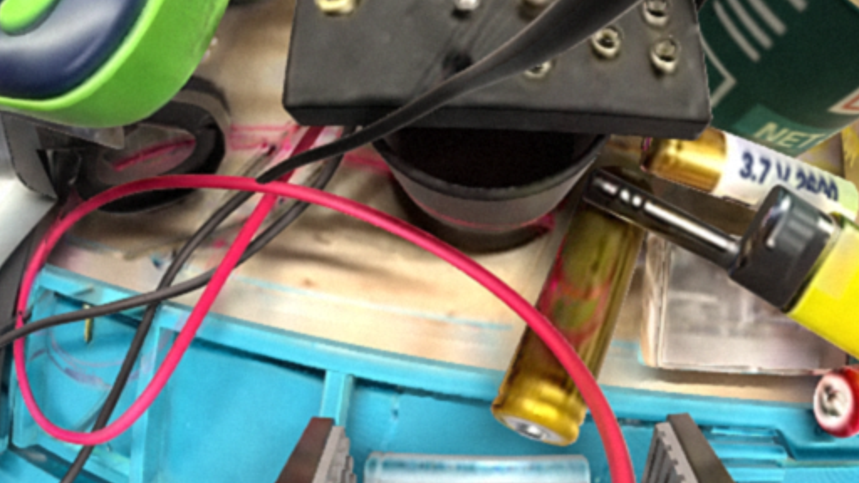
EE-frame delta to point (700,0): right: 4 centimeters, then up: 9 centimeters, then forward: 2 centimeters
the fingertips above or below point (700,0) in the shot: below
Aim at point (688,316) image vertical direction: up
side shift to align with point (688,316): right: 5 centimeters
